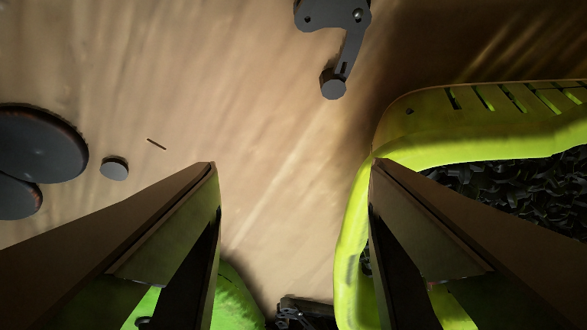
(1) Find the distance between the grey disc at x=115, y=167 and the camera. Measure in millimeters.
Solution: Somewhere near 217 millimetres.
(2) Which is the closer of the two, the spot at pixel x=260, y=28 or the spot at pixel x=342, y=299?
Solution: Going with the spot at pixel x=260, y=28.
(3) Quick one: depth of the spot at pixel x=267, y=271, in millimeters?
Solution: About 308 millimetres.
